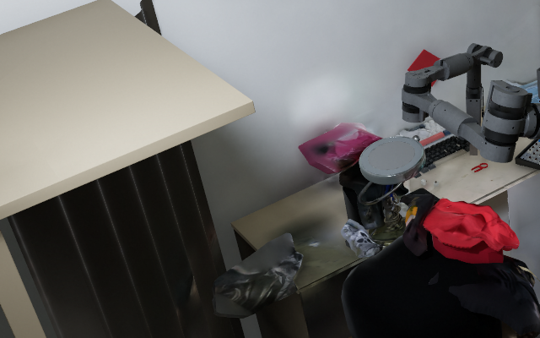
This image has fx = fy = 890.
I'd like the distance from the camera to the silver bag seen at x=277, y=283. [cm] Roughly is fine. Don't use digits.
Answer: Two hundred thirty-nine centimetres
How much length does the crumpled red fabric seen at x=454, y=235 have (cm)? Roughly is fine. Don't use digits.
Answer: Twenty-four centimetres
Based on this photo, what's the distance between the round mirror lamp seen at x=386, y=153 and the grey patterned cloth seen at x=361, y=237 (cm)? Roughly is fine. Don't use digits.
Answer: Twenty-six centimetres
